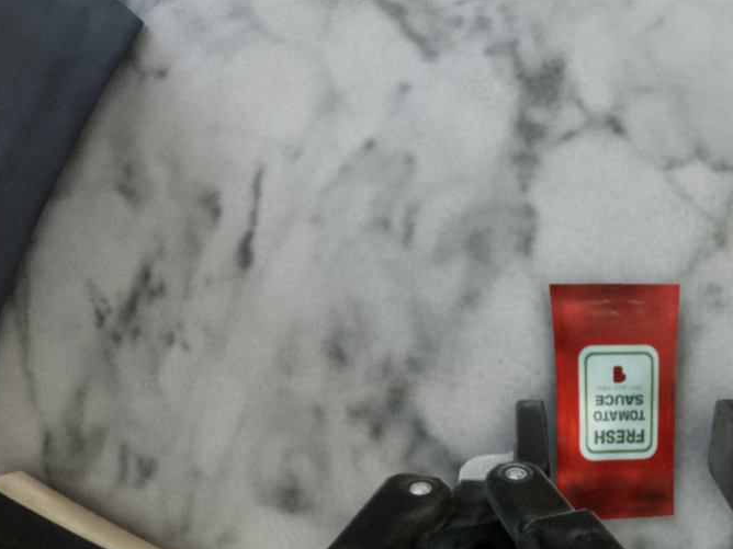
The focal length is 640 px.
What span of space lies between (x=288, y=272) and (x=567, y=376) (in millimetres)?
83

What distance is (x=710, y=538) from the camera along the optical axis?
0.487 ft

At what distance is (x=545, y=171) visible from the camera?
0.564ft

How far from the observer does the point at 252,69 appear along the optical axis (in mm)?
195

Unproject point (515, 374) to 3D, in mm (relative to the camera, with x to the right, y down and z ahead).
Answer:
(39, 26, 166)

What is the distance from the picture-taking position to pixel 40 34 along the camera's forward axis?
16.6 centimetres

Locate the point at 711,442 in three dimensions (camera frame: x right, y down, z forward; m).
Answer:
(0.091, 0.044, 0.150)

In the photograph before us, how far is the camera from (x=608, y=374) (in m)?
0.15

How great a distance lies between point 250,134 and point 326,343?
68mm

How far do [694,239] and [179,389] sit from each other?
15.4 centimetres

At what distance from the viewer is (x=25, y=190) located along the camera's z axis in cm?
19.2

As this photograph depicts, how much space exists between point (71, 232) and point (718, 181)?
0.658 ft

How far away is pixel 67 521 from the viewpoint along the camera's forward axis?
6.86 inches

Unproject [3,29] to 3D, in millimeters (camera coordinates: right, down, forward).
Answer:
(-102, -69, 152)

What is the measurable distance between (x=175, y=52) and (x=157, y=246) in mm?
65

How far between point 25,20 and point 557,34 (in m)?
0.15

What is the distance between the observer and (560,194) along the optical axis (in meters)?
0.17

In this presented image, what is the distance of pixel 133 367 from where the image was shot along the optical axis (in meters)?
0.19
